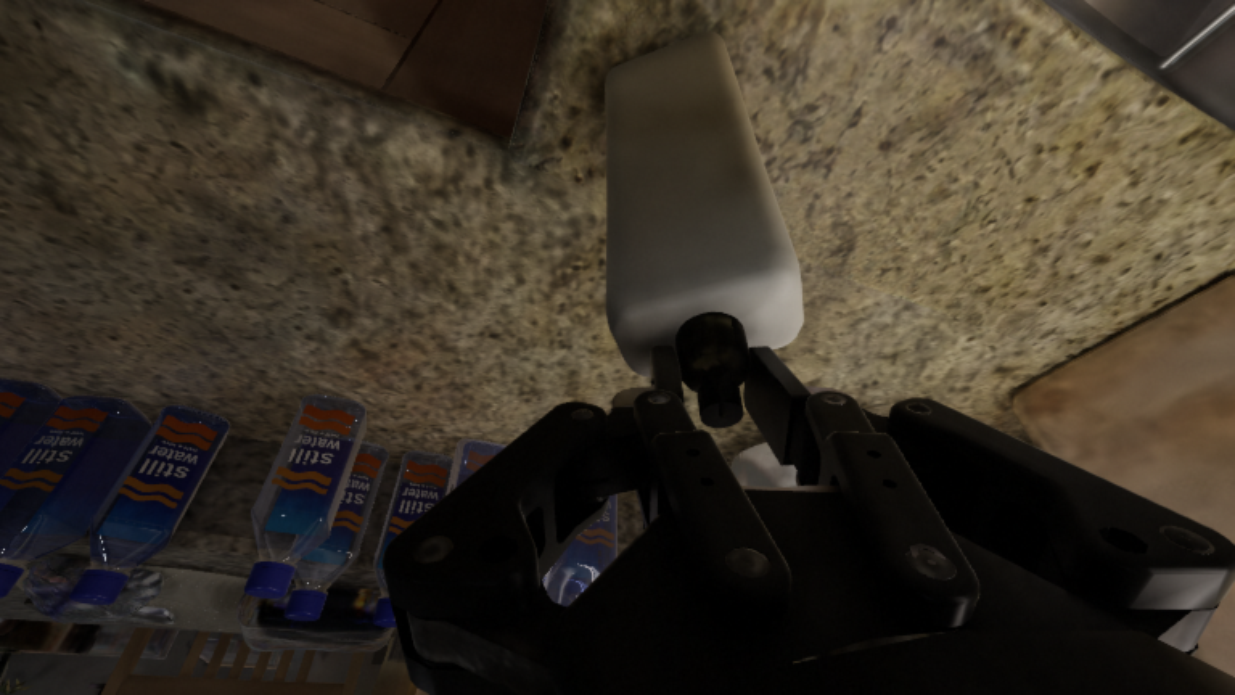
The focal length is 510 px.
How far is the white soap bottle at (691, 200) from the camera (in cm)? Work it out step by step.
Physical size ≈ 6.1 cm
Endpoints: (606, 220), (770, 183)
Size in the image = sqrt((770 - 606)^2 + (220 - 183)^2) = 168 px
Distance from the camera = focal length * physical size / size in the image = 510 * 6.1 / 168 = 18.5 cm
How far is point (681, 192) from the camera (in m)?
0.189
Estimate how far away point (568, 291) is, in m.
0.404
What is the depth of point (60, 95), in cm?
28.5
